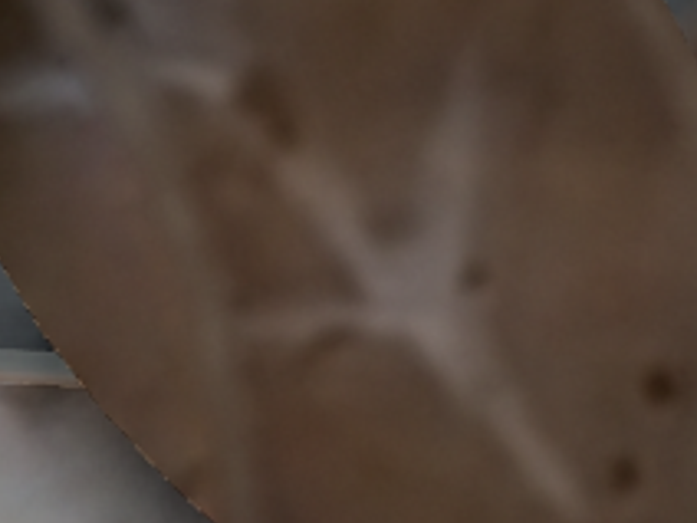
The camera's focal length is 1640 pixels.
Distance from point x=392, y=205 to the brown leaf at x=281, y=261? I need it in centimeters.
~0.7 cm

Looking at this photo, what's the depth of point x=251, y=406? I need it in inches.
~3.6 in

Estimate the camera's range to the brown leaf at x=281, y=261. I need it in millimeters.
~90 mm

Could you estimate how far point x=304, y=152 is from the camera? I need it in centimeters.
~8.9 cm

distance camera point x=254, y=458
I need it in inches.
~3.6 in

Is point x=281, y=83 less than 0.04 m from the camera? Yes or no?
no

